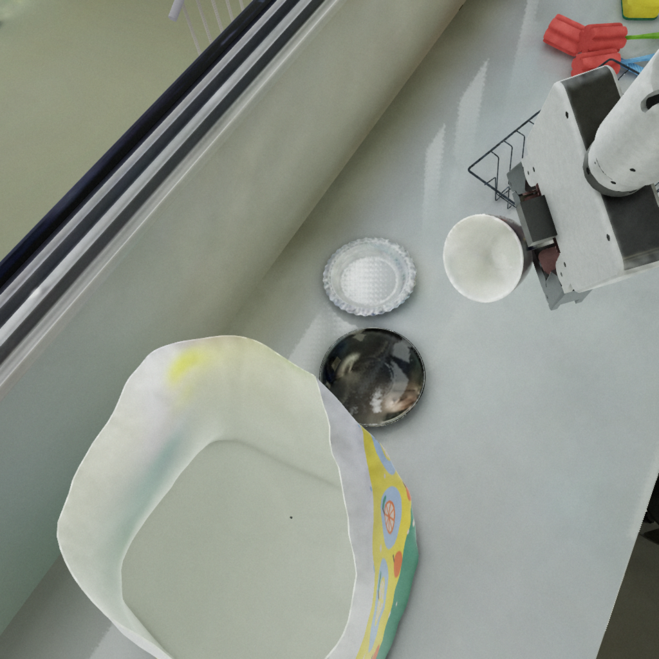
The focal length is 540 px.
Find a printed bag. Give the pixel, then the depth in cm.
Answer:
(204, 526), 74.2 cm

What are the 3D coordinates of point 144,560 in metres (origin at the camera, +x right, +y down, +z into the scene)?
(-0.250, 0.312, 0.729)

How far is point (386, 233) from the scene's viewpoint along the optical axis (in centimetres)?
94.5

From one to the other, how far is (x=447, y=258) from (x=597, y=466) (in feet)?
1.151

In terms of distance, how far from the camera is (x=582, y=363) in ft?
2.611

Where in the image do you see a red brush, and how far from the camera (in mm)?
(605, 31), 1020 mm

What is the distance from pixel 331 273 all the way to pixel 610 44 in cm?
71.4

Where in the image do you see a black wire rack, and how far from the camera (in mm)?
(504, 195), 851 mm

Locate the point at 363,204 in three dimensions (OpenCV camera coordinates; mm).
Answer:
(61, -228, 981)

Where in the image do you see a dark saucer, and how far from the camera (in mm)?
(381, 371), 818 mm

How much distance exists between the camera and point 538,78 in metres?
1.079

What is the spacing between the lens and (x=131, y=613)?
2.241 ft

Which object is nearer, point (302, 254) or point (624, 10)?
point (302, 254)

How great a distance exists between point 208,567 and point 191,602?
4.4cm

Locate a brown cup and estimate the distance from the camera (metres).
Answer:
[488,254], 0.703 metres

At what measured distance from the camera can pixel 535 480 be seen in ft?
2.388

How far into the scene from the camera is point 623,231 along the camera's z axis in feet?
1.258

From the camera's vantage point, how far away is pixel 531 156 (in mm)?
511

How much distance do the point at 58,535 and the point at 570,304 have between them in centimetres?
75.1

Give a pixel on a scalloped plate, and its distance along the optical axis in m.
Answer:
(364, 269), 0.908 m

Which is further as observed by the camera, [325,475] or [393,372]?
[393,372]

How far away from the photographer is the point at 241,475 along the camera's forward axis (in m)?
0.767
